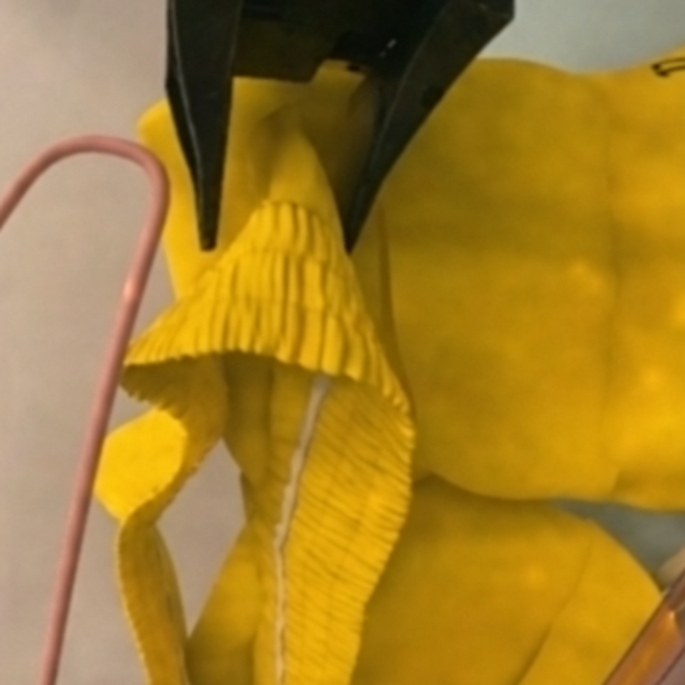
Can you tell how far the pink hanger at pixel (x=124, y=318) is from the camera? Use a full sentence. Judging by eye, the pink hanger at pixel (x=124, y=318) is 108 mm from the camera.
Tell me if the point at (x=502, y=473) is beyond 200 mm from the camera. Yes.
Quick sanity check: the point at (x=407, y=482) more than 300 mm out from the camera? No.
